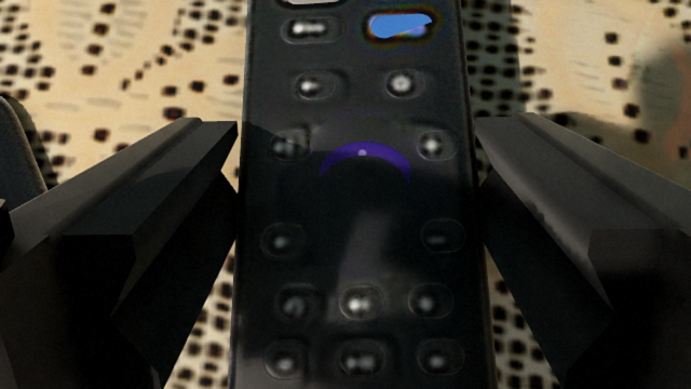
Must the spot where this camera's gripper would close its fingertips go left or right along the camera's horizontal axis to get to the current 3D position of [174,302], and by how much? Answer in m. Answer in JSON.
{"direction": "left", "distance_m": 0.026}

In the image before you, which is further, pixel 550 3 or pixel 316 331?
pixel 550 3

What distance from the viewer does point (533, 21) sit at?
15.9 centimetres

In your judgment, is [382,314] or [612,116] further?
[612,116]

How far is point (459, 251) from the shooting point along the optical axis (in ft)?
0.32

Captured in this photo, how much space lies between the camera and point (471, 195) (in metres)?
0.10

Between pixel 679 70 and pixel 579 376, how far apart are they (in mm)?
134

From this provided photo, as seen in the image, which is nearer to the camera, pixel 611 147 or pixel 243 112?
pixel 243 112

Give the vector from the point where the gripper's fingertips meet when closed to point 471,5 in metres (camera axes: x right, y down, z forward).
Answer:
(0.038, -0.054, 0.050)

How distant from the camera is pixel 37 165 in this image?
148mm

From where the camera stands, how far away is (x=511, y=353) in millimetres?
137

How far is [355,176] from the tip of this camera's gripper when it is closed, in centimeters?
0.8

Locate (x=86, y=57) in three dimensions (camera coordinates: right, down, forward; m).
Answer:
(-0.081, -0.043, 0.159)

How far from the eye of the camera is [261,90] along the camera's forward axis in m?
0.11

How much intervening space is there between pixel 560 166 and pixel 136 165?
6.2 centimetres

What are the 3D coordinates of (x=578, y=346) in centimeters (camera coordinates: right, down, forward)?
(2.8, 1.8, 6.0)

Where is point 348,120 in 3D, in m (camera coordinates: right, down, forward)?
(0.001, -0.015, 0.105)

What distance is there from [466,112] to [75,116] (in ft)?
0.39

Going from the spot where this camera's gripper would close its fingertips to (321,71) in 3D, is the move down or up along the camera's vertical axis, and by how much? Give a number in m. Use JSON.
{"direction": "up", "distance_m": 0.020}

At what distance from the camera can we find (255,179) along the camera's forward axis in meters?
0.10

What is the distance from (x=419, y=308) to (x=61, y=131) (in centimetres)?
12.3

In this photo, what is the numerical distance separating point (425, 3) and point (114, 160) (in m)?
0.07

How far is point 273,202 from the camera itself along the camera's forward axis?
0.10 m

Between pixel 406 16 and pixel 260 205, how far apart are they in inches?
2.05

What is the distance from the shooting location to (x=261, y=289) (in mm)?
97
